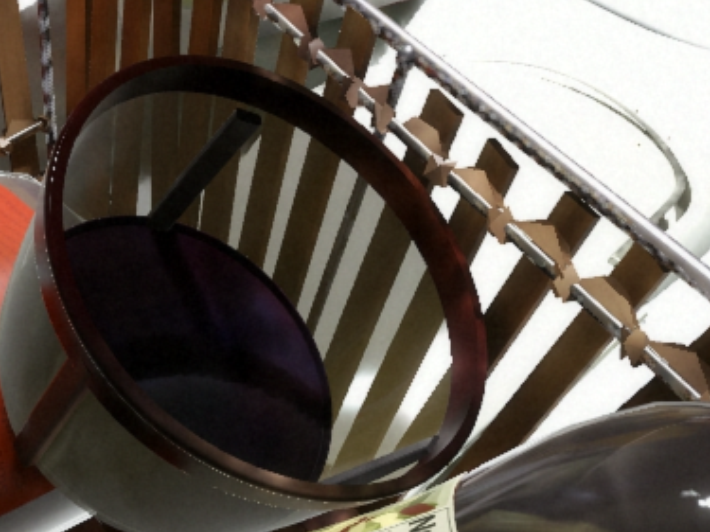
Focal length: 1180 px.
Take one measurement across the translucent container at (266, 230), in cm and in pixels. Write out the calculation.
Actual size ≈ 8.8 cm
Opposite edges: (23, 242), (482, 397)
Size in the image = √((482 - 23)² + (397 - 242)²) = 484 px
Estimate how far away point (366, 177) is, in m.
0.24
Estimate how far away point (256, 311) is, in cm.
26.4
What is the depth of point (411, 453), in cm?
21.8
